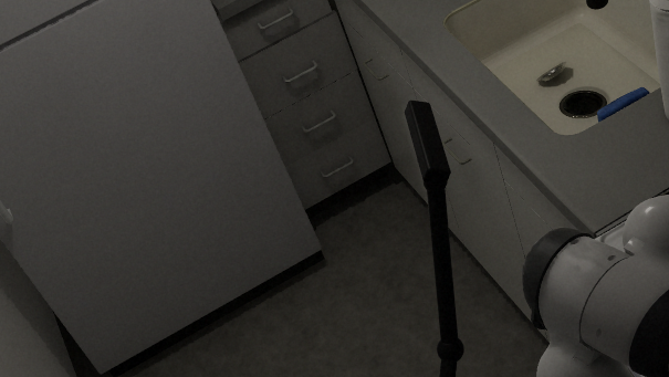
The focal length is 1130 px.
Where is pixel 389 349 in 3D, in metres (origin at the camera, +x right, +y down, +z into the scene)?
(0.157, 0.457, 3.208)

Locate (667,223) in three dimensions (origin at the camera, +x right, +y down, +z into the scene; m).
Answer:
(0.367, 0.039, 1.238)

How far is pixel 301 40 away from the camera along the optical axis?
318.1cm

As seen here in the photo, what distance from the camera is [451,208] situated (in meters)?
3.165

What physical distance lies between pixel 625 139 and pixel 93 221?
57.90 inches

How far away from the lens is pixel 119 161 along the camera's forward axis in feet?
9.717

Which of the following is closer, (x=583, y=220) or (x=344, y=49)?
(x=583, y=220)

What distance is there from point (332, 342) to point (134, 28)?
43.13 inches

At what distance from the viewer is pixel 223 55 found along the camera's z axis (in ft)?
9.559

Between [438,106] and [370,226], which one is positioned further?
[370,226]

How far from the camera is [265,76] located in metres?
3.201

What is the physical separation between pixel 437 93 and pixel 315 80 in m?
0.680

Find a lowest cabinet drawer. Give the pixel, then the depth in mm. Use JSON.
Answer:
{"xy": [313, 181], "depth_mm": 3487}

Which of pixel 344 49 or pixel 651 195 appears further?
pixel 344 49

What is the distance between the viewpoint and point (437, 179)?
1.722m

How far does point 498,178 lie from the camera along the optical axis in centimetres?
257.4

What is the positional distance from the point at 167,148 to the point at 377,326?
2.647 ft

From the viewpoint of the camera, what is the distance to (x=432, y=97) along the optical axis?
8.957ft
